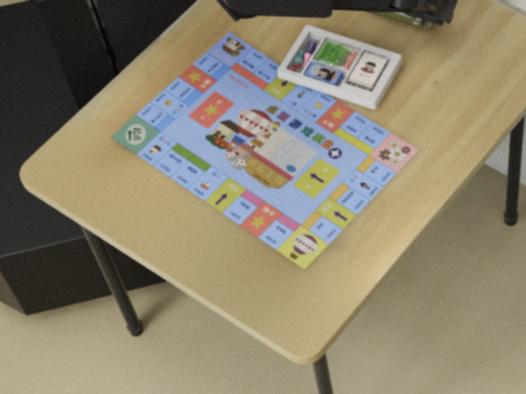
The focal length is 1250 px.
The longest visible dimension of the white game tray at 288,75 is 0.18 m.
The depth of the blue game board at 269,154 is 2.02 m.
